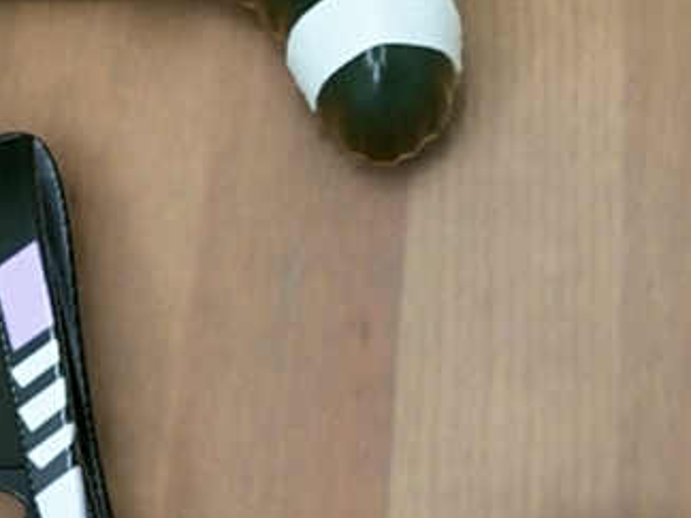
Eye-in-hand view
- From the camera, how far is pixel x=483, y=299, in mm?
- 273mm.
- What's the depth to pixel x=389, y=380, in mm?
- 270mm.
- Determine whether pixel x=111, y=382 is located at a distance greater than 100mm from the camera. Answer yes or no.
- Yes.
